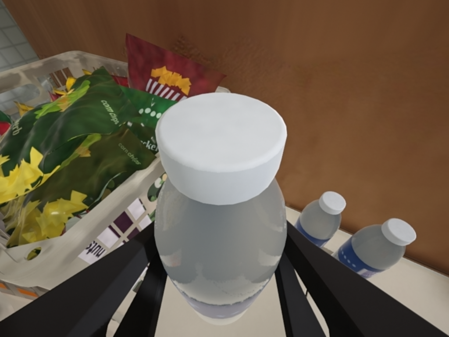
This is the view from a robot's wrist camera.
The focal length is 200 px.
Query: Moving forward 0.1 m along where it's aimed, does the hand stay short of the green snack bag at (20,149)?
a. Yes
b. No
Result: b
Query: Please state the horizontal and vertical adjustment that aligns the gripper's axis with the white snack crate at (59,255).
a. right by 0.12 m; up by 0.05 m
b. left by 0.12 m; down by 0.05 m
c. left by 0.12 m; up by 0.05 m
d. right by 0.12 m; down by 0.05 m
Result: b
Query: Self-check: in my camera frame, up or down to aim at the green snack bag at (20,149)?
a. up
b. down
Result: a
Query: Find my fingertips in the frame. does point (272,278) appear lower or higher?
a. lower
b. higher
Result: a
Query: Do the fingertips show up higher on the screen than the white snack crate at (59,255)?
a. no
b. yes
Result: b
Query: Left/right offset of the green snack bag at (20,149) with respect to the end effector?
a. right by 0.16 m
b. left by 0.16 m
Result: b
